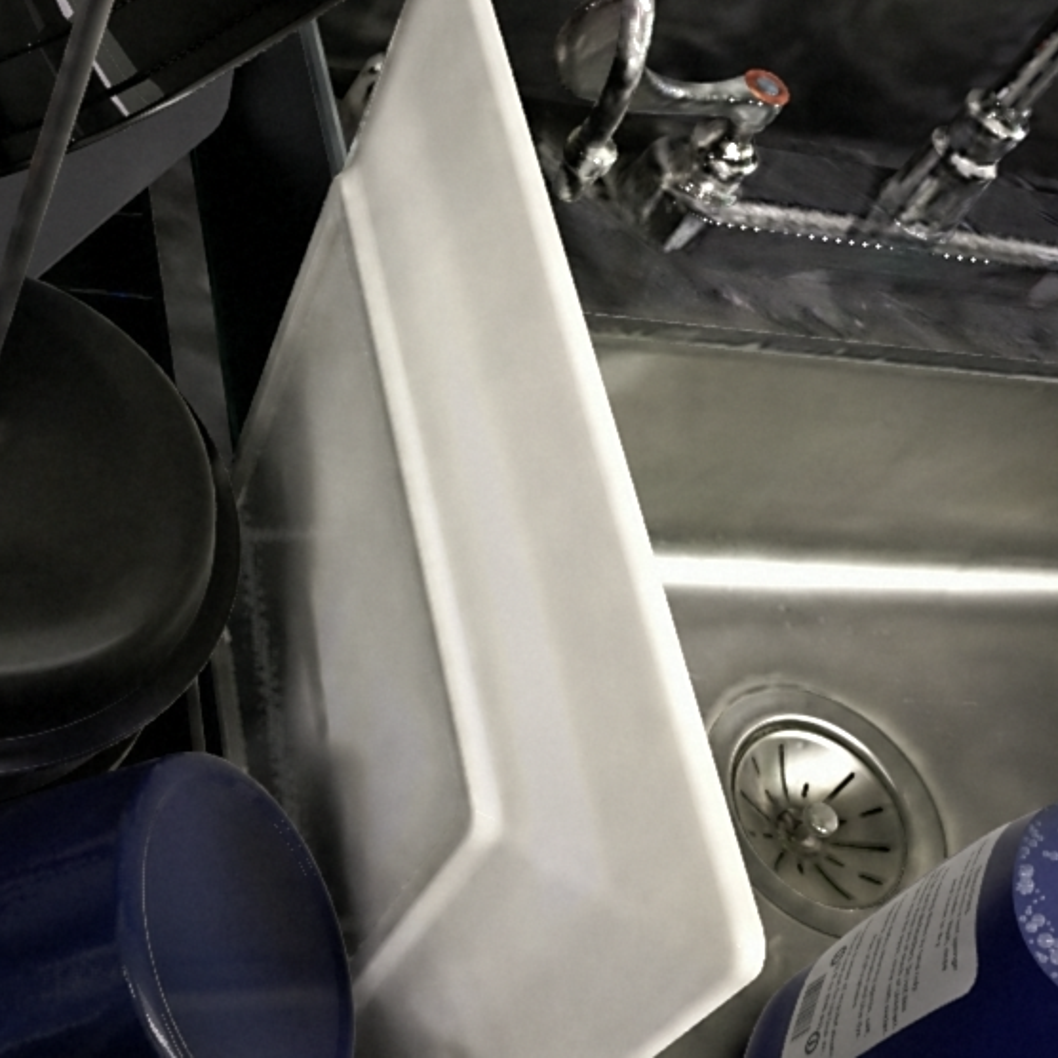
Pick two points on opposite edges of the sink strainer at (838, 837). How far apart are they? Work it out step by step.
True span ≈ 8.3 cm
Edge pixels: (747, 747), (892, 891)
Span in the image = √((892 - 747)² + (891 - 747)²) = 204 px
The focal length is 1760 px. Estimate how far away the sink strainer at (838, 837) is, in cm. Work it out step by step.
Distance = focal length × true span / span in the image = 1760 × 8.3 / 204 = 71.6 cm
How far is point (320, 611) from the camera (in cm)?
30.4
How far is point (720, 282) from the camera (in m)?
0.673
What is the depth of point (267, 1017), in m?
0.252
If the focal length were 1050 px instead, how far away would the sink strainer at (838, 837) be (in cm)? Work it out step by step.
Distance = focal length × true span / span in the image = 1050 × 8.3 / 204 = 42.7 cm
